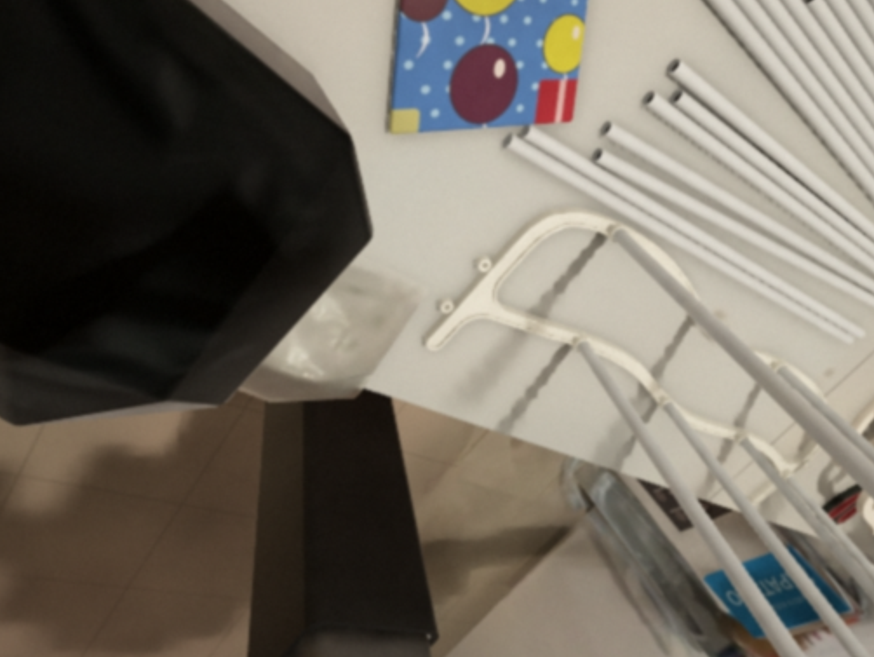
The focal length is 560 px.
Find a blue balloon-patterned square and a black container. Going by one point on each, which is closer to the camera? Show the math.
Blue balloon-patterned square: at (514, 25), depth: about 34.8 cm
Black container: at (115, 223), depth: about 18.4 cm
Depths: 18.4 < 34.8
Answer: black container
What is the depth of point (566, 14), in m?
0.35
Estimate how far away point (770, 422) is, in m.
0.68
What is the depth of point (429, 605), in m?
0.62
